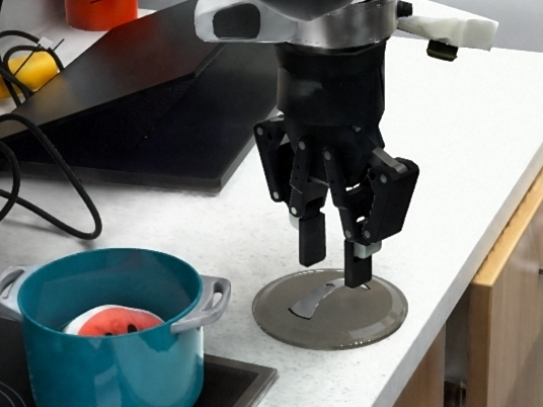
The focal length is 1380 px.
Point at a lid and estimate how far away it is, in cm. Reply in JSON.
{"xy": [310, 324], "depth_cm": 96.2}
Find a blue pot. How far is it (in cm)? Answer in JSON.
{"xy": [101, 390], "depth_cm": 82.2}
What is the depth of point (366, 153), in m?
0.907
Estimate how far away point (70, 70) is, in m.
1.390
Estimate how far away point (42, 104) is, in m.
1.280
